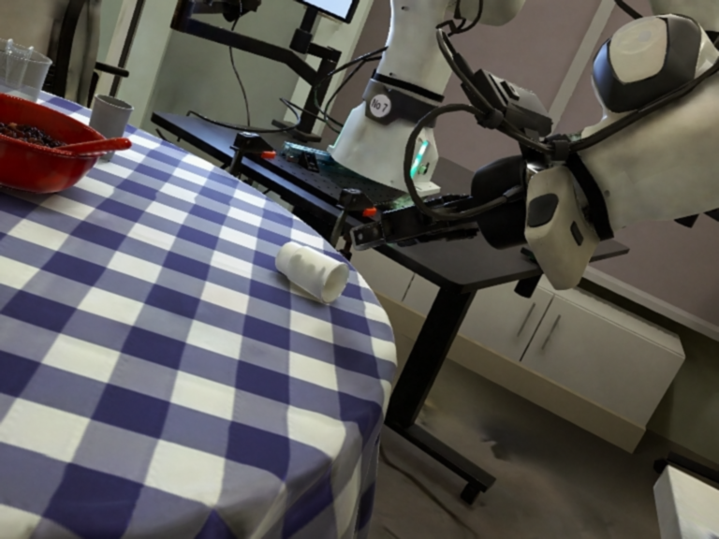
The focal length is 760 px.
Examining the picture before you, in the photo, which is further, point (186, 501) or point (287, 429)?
point (287, 429)

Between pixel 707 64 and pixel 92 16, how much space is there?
161.9 centimetres

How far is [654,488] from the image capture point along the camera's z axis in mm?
717

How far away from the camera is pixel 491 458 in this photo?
7.450 ft

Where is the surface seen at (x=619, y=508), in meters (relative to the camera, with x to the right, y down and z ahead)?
(0.791, 0.728, 2.302)

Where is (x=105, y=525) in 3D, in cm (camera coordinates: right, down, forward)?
(-12.2, 12.3, 36.4)

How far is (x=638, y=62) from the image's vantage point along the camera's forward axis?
1.907ft

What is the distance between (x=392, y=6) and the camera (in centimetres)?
114.1

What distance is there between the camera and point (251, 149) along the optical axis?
113.6 centimetres

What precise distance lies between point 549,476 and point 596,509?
163mm

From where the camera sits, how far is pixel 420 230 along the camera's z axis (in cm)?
62.6

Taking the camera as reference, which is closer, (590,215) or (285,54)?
(590,215)

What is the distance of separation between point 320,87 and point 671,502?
3.493 ft

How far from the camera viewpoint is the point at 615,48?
603 millimetres

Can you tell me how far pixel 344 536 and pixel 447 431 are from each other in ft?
5.92

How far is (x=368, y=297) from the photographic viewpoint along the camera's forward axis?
32.26 inches

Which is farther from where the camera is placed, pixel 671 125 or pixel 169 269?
pixel 169 269
